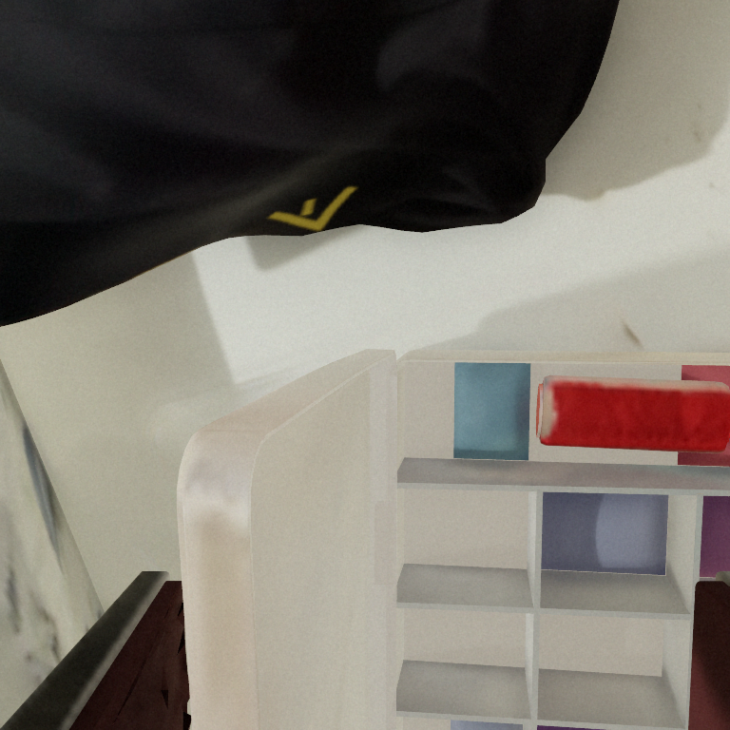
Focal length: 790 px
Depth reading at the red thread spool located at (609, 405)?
Around 21.8 centimetres.
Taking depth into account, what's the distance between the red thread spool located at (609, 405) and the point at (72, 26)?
Looks like 15.9 centimetres.
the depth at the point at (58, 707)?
6.6 centimetres, roughly.
